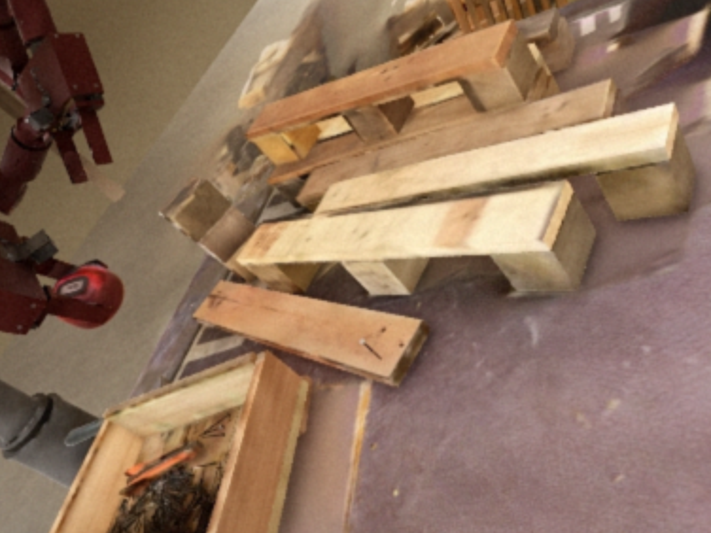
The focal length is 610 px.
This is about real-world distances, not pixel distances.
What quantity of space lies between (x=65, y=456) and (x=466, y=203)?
1154 mm

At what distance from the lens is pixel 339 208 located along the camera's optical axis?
915mm

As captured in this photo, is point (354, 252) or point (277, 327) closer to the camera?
point (354, 252)

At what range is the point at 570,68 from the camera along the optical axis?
0.954 meters

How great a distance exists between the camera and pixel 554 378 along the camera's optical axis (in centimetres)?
60.0

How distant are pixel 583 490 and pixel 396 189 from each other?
1.557ft

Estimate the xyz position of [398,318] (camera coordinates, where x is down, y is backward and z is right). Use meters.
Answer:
(0.068, -0.785, 0.058)

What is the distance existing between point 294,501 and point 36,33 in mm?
713

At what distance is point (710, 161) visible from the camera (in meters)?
0.651

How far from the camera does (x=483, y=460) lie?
594 millimetres

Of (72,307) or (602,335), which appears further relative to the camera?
(72,307)

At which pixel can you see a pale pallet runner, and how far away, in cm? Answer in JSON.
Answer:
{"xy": [641, 176], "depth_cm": 61.2}

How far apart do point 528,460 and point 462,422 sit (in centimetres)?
9.4

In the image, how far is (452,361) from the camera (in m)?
0.704

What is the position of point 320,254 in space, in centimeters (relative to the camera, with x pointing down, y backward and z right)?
(-1.7, -86.4, -4.6)

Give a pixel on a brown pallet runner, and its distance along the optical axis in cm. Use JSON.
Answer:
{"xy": [449, 116], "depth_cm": 93.0}

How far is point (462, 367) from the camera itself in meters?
0.689

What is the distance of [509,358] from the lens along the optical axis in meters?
0.654

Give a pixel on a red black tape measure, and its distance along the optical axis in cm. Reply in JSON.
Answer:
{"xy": [70, 282], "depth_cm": 73.8}

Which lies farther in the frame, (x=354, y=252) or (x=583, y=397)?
(x=354, y=252)
